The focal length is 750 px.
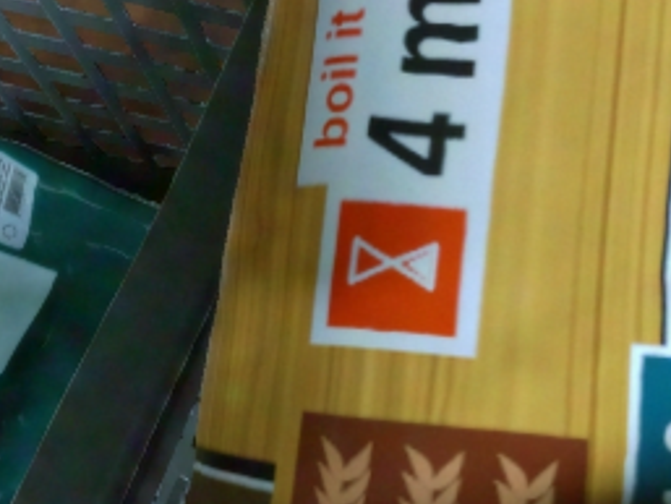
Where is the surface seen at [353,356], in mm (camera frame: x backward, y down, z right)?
(-81, 11, 2)

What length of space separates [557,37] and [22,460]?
365mm

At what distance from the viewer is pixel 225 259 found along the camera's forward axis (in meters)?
0.102

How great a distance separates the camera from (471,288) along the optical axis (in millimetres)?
78

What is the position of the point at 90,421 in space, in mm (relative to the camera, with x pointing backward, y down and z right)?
(-166, 36, -48)

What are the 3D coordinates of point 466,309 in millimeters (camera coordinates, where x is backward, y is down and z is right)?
(-78, 6, 14)

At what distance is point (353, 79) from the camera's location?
9.0cm

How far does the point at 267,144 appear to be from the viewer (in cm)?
9.7

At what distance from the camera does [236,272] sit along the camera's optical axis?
3.83 inches

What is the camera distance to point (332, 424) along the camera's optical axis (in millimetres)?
81

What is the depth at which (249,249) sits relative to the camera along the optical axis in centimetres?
9.6

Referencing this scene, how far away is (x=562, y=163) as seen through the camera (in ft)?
0.263

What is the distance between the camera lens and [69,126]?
48.3 centimetres
